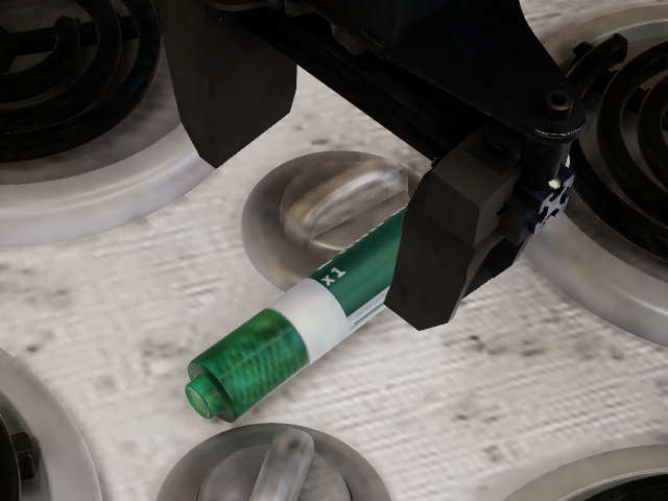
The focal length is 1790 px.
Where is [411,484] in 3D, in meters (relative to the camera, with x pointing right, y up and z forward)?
(0.018, -0.054, 0.413)

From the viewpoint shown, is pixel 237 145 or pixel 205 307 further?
pixel 205 307

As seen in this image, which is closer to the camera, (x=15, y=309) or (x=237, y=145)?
(x=237, y=145)

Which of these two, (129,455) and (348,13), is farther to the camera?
(129,455)

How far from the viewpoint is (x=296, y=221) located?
0.449 metres

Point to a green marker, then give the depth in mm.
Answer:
(313, 313), 421 mm

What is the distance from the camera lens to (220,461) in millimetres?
401

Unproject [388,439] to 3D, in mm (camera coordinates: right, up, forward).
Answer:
(13, -45, 422)

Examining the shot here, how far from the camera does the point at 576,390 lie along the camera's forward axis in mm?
435

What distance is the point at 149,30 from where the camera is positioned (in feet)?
1.611

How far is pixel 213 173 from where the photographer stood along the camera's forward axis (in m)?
0.481

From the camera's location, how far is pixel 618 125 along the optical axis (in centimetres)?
47.5

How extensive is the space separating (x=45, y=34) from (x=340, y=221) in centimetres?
10.7

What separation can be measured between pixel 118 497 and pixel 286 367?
0.049 m

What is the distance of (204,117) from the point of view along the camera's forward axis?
0.383 meters

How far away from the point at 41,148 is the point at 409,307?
135 mm

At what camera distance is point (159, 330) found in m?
0.441

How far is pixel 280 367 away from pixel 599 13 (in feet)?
0.597
